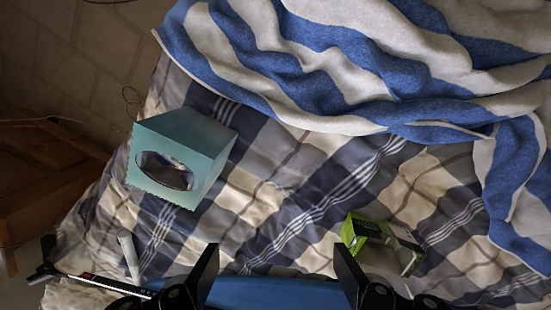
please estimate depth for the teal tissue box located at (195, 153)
I'd say 23.3 cm.
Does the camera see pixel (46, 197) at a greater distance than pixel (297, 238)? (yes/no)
Yes.
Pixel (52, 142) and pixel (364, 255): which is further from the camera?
Pixel (52, 142), I'd say.
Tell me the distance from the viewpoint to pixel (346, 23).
The depth is 20.5 cm.
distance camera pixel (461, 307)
Close to 53.2 cm.
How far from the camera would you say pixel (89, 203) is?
Maybe 59.2 cm.
